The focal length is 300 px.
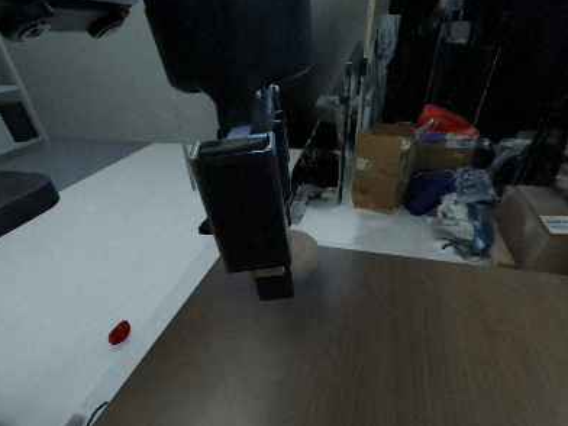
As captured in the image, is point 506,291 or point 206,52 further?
point 506,291

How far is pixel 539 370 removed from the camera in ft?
0.496

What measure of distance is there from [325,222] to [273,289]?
4.837 ft

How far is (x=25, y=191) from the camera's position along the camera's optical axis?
0.705 ft

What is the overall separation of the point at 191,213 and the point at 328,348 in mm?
1700

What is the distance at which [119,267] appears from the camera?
137.3cm

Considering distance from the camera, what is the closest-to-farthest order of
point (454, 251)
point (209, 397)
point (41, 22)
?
1. point (41, 22)
2. point (209, 397)
3. point (454, 251)

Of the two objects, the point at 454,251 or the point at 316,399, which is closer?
the point at 316,399

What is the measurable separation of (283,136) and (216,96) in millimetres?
39

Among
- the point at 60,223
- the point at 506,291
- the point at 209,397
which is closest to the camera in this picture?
the point at 209,397

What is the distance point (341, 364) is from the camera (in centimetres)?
16.1

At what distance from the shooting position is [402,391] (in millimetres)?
145

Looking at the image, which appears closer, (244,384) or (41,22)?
(41,22)

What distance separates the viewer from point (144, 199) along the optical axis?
196.8 centimetres

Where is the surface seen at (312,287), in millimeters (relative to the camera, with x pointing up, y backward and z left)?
(-56, -216, -21)

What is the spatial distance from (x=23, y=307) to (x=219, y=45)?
1500 millimetres

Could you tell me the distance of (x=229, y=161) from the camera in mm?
113

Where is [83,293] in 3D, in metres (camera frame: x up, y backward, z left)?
(-0.336, -1.235, 0.807)

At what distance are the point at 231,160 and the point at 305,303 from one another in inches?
4.95

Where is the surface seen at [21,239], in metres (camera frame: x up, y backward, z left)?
(-0.153, -1.611, 1.348)

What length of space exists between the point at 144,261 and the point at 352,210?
1.110m

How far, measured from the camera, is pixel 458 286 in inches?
8.25

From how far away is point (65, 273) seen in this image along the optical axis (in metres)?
1.354
